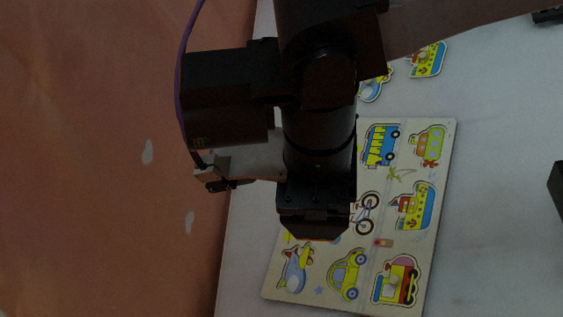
**Question:** From the camera's point of view, how much farther is the spot at column 524, row 35 than the spot at column 539, row 172?
**Answer:** The gap is 12.4 centimetres.

**Question:** Please give distance of the spot at column 405, row 116 from the spot at column 365, row 184.
**Answer:** About 12.6 centimetres, straight-line.

**Question:** What's the range from the camera to the spot at column 361, row 9?
**Answer:** Roughly 36.7 centimetres.

